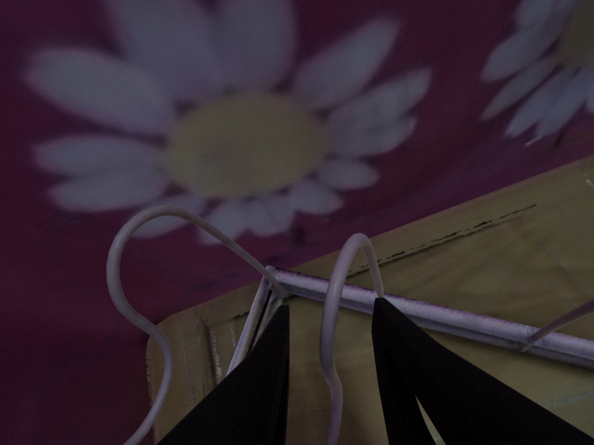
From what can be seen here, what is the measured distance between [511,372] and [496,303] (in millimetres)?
47

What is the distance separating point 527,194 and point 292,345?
22.2 cm

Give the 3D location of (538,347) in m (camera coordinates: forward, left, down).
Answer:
(0.265, -0.162, 0.084)

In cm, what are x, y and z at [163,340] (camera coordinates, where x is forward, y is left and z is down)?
(18.0, 6.1, 5.4)

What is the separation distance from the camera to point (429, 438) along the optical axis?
100 millimetres

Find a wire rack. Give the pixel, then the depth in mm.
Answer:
(556, 342), 234 mm

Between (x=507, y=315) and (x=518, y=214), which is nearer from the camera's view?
(x=507, y=315)

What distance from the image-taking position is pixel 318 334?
0.313 metres

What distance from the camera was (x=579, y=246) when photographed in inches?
11.26

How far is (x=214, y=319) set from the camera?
0.345 metres

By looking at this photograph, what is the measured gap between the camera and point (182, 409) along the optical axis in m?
0.320

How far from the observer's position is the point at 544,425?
6.0 centimetres

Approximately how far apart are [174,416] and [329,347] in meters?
0.259

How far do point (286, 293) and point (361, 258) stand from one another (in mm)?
69

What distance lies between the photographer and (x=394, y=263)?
0.320 m

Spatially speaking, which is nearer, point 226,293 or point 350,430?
point 350,430

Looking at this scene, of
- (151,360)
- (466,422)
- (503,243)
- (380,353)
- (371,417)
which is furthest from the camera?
(151,360)

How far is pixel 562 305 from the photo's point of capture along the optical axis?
27.4 centimetres
